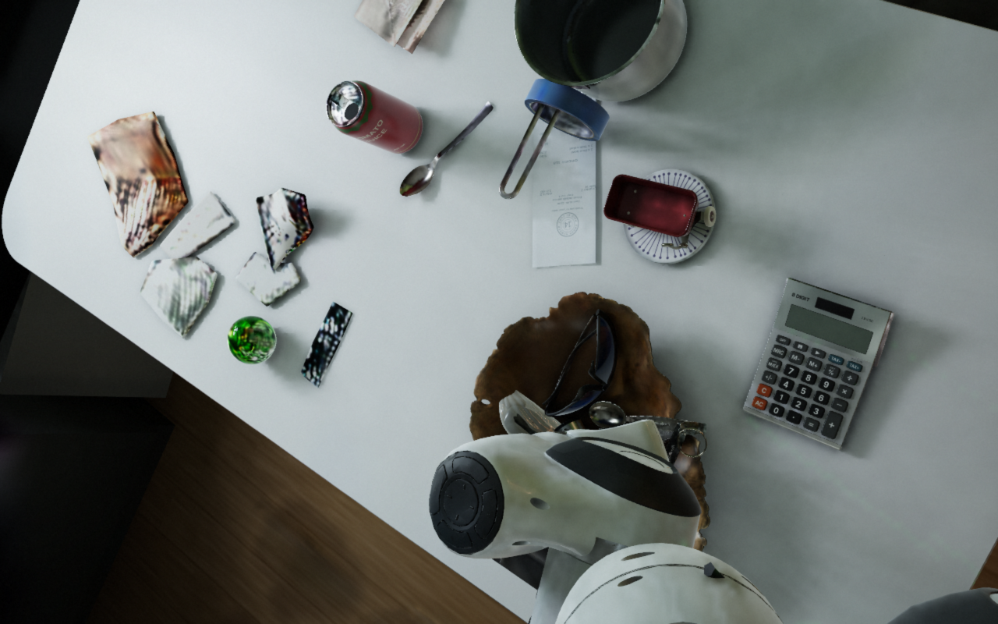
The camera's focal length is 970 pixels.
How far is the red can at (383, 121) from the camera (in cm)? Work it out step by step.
Actual span: about 12.7 cm
Edge pixels: (328, 96), (419, 138)
Apparent span = sqrt((419 - 328)^2 + (138 - 96)^2) = 100 px
Depth = focal length * actual span / apparent span = 970 * 12.7 / 100 = 123.2 cm
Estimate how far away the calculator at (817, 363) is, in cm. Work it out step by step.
Actual span: about 14.2 cm
Edge pixels: (795, 432), (841, 294)
Apparent span = sqrt((841 - 795)^2 + (432 - 294)^2) = 145 px
Depth = focal length * actual span / apparent span = 970 * 14.2 / 145 = 95.0 cm
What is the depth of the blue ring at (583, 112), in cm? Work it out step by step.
Actual span: about 9.1 cm
Edge pixels: (529, 90), (604, 128)
Apparent span = sqrt((604 - 529)^2 + (128 - 90)^2) = 84 px
Depth = focal length * actual span / apparent span = 970 * 9.1 / 84 = 105.1 cm
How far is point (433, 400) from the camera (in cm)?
118.2
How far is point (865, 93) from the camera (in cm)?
96.3
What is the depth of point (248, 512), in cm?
228.7
